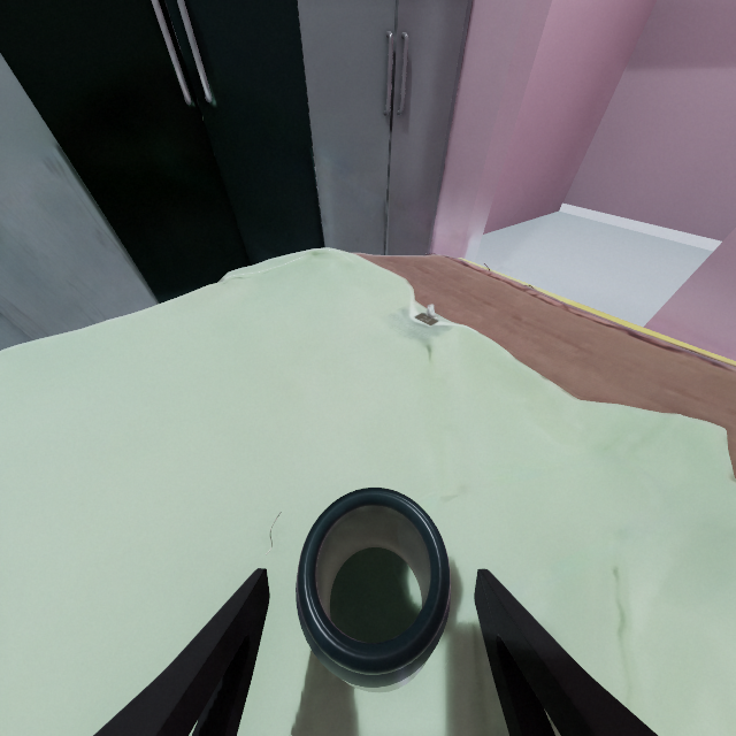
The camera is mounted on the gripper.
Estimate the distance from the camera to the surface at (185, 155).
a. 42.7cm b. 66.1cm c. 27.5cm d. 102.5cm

b

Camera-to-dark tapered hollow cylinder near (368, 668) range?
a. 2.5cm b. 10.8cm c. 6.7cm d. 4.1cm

d

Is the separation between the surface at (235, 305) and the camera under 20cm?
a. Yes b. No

b

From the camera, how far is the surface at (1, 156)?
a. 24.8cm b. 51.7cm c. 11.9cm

b

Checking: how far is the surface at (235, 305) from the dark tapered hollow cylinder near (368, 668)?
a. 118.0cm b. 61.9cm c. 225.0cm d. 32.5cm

d

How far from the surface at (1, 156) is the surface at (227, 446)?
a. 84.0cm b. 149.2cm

a

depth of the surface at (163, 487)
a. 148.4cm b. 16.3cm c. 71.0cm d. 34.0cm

b

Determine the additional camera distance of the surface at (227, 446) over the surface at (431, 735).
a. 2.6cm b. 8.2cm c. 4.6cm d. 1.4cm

b

